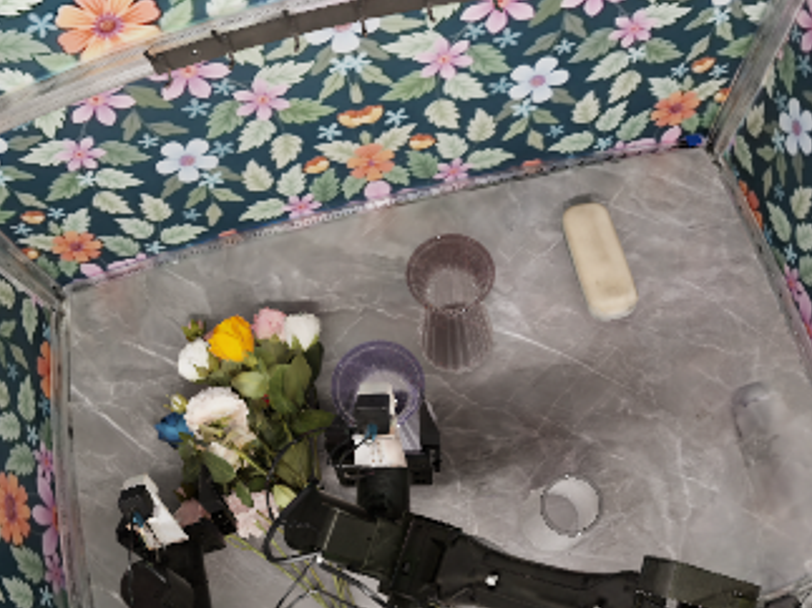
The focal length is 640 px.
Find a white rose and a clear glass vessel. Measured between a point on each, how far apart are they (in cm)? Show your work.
White rose: pixel (222, 428), depth ≈ 76.8 cm
Clear glass vessel: pixel (556, 516), depth ≈ 80.7 cm
Offset in the image plane ≈ 44.5 cm
Depth offset = 80.7 - 76.8 = 3.9 cm
Straight-line distance = √(offset in the image plane² + depth offset²) = √(44.5² + 3.9²) = 44.7 cm
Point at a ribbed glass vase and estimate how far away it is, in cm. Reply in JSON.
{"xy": [451, 322], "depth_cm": 74.5}
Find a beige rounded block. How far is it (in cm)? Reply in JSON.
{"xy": [602, 290], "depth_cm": 88.3}
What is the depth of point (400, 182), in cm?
98.3
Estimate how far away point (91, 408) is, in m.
0.837
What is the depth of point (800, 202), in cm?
90.7
